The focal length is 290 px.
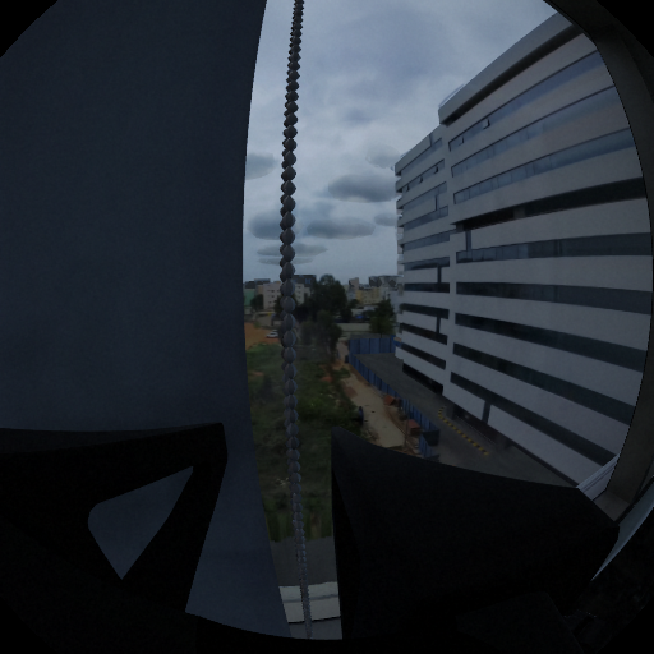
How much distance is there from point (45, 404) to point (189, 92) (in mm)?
179

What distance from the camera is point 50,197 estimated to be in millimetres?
90

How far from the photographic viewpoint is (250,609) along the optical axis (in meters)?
0.146

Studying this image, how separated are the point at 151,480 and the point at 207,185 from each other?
11.2cm

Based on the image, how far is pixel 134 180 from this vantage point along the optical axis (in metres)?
0.101

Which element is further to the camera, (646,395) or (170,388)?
(646,395)

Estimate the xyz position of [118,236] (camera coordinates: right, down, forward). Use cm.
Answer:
(-9.4, -4.0, 10.3)

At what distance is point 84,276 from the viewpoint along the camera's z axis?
0.334 ft

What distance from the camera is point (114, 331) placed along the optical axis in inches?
4.27

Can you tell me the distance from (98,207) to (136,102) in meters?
0.058

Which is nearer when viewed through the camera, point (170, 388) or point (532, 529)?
point (532, 529)

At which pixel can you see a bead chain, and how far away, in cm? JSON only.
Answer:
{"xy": [291, 388], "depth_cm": 10.3}

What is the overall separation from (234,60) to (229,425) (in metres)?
0.183

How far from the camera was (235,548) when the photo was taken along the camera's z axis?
13.5cm

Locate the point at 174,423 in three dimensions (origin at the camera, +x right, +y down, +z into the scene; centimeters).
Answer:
(-7.2, 4.5, 11.9)

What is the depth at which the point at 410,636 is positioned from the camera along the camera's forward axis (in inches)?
0.34

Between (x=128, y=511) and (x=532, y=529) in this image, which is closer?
(x=532, y=529)

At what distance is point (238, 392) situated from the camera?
123 mm
